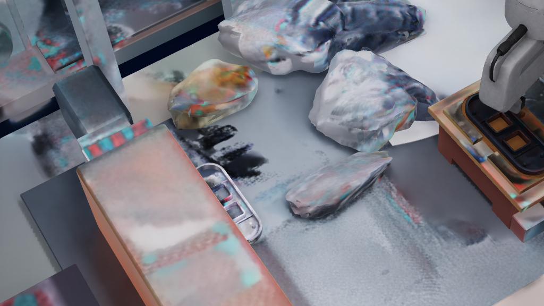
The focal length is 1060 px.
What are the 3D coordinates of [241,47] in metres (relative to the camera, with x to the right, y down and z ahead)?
(-0.041, -0.144, 1.441)

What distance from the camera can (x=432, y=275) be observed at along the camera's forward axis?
1284 mm

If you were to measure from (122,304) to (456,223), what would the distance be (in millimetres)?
424

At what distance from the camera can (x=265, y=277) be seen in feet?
3.794

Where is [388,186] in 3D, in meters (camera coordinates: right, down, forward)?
(0.150, 0.043, 1.368)

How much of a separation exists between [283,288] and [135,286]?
182 millimetres

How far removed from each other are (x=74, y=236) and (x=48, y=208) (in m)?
0.060

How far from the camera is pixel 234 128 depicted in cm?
144.7

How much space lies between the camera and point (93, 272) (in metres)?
1.329

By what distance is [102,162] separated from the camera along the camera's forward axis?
4.170 ft

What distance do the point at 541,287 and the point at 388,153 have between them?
0.634 m

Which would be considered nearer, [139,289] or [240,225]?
[139,289]

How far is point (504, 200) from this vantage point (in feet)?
4.214

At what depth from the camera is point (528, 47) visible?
1175 mm

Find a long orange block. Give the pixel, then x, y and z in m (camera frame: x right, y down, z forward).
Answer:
(143,220), at (-0.148, 0.078, 1.215)

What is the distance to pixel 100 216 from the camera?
1.267 metres

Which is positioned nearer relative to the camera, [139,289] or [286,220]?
[139,289]

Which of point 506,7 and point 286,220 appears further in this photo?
point 286,220
